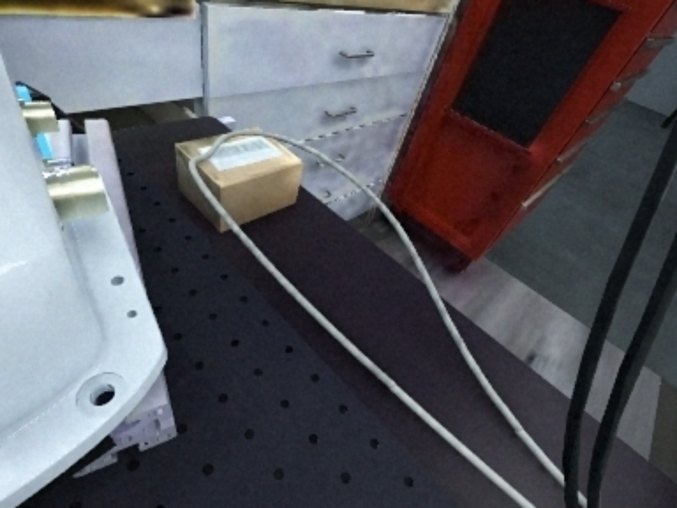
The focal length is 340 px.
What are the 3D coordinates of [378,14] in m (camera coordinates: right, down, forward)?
(0.089, -0.549, 0.795)

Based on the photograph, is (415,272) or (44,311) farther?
(415,272)

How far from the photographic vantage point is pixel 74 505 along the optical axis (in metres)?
0.15

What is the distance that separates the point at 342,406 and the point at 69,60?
1.828ft

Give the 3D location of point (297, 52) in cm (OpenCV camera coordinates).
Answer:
(-8.6, -40.9, 69.2)

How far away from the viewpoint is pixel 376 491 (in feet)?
0.60

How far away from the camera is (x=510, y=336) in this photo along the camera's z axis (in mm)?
1304

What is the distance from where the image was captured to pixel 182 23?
51.8 centimetres

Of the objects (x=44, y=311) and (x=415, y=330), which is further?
(x=415, y=330)

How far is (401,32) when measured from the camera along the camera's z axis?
0.89 metres

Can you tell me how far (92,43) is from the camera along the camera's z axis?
45.1 cm

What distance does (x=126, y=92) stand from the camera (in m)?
0.52

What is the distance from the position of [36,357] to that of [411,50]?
1098 mm

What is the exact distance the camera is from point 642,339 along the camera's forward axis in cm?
11.9

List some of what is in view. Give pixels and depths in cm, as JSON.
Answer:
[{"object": "light grey cable", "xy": [244, 237], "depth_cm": 25.4}, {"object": "drawer", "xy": [357, 104], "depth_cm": 95.6}]

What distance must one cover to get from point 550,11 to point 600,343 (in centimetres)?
111.7

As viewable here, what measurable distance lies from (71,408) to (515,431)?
25.4 centimetres

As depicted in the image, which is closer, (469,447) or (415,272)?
(469,447)
